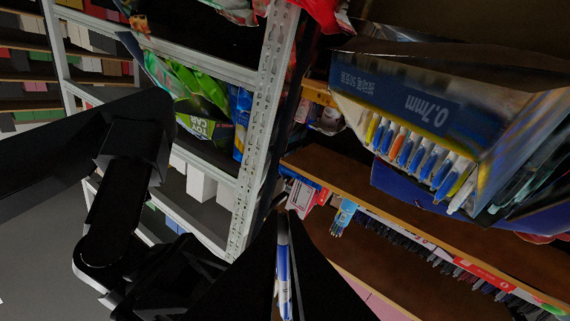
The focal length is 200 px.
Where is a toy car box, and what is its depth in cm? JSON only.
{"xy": [211, 125], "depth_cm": 65.9}
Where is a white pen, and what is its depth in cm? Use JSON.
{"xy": [471, 185], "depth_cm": 19.1}
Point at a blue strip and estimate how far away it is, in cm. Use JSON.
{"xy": [283, 169], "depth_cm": 69.9}
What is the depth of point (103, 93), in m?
1.270
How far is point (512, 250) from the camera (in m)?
0.558
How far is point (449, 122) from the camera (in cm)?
13.8
